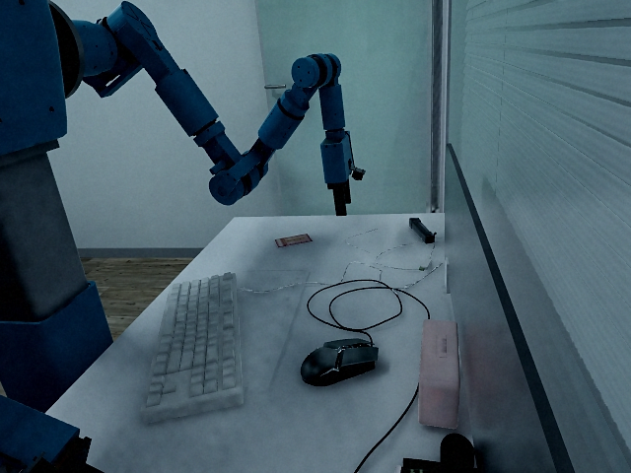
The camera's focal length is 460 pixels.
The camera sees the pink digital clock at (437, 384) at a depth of 53 centimeters.
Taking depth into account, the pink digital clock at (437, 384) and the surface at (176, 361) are 38 centimeters apart.
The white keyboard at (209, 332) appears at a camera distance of 74 centimeters.
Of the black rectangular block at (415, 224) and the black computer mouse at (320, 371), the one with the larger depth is the black rectangular block.
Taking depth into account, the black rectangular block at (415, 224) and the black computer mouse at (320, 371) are 58 centimeters apart.
